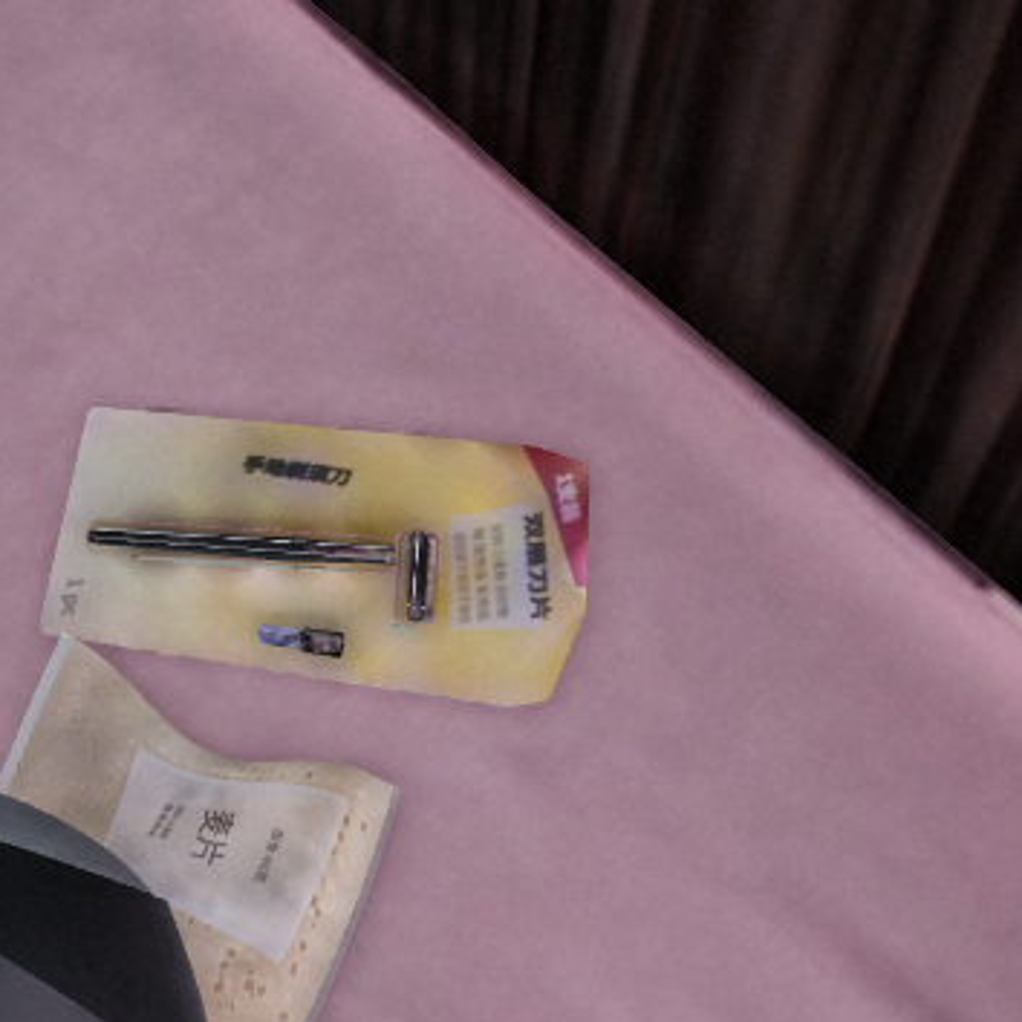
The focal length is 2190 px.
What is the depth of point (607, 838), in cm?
73.6
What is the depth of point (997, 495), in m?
0.902
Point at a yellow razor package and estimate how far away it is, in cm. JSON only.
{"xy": [500, 526], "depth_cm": 78.7}
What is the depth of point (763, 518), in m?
0.785
